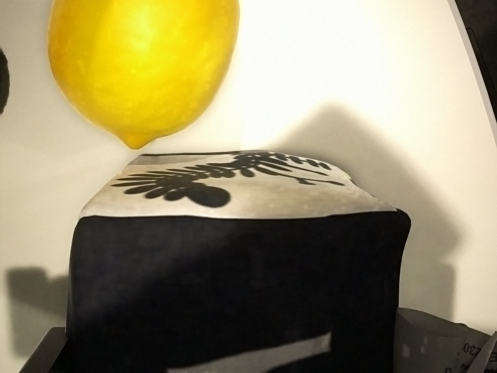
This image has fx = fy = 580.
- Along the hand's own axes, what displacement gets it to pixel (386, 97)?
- 0.044 m to the right, 0.060 m up and 0.057 m forward
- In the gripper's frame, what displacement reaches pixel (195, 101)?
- 0.017 m to the left, 0.062 m up and 0.015 m forward
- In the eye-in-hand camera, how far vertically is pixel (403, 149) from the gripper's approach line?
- 0.042 m up
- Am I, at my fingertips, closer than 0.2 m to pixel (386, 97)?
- Yes
